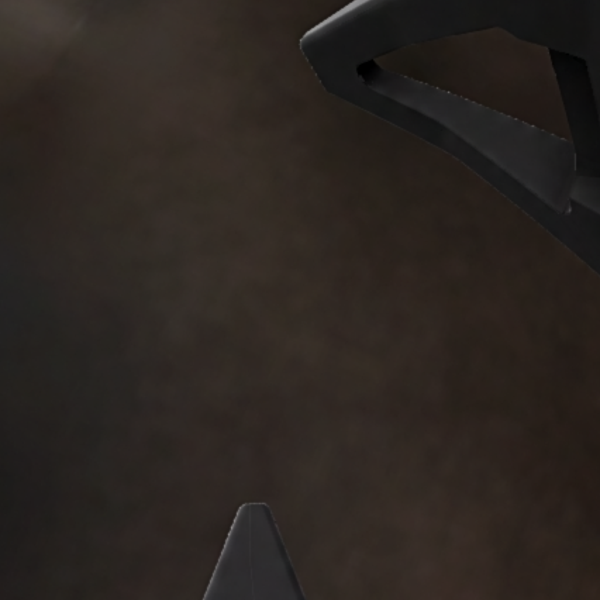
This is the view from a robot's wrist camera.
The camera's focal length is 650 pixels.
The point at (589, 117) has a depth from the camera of 88 mm.
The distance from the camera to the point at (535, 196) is 106 mm.
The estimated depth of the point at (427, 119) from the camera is 118 mm.
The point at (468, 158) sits 118 mm from the camera.
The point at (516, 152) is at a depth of 110 mm.
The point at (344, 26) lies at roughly 111 mm from the camera.
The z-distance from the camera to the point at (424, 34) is 96 mm.
